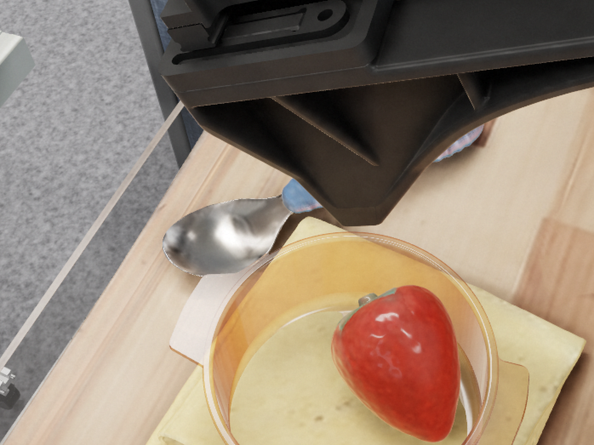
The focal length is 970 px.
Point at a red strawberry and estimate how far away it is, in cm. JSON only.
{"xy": [401, 331], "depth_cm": 28.6}
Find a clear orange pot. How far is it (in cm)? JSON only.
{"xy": [316, 284], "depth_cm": 33.0}
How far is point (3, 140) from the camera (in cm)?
122.6
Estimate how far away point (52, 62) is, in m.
1.31
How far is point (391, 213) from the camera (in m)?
0.37
